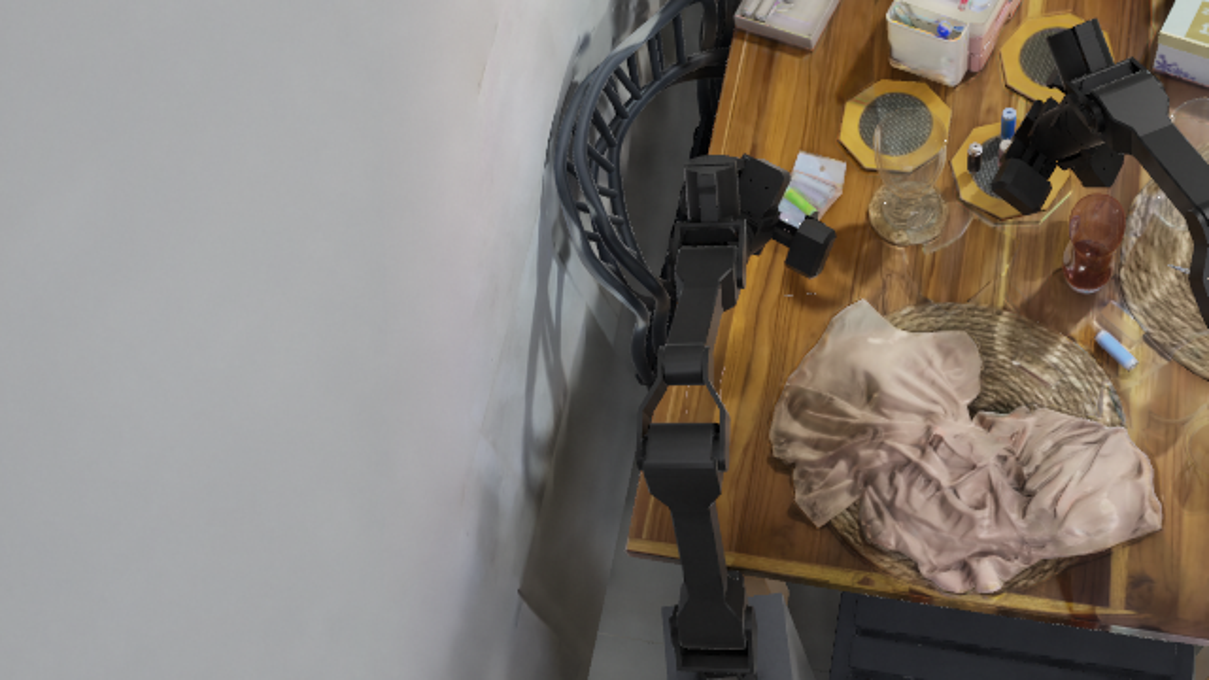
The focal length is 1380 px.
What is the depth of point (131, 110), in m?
0.99
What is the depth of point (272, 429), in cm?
122.8
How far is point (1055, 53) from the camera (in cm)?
150.6
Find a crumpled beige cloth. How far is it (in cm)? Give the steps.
Location: (981, 526)
Endpoints: (787, 378), (1120, 541)
Apparent span = sqrt((1120 - 787)^2 + (541 - 378)^2) = 371 px
True span ≈ 40.8 cm
Distance from the camera = focal length * true span / apparent span = 1380 * 40.8 / 371 = 151.8 cm
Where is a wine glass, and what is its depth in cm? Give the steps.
Location: (907, 133)
Endpoints: (876, 169), (942, 169)
Apparent span = 942 - 876 = 66 px
True span ≈ 7.5 cm
Distance from the camera = focal length * true span / apparent span = 1380 * 7.5 / 66 = 156.8 cm
